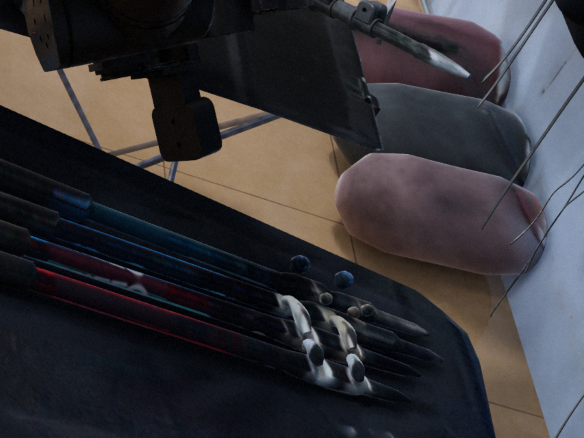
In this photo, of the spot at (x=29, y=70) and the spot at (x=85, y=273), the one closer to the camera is the spot at (x=85, y=273).
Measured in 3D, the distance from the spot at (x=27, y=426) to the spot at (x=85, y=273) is 0.20 m.
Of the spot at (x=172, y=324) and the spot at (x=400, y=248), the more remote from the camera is the spot at (x=400, y=248).
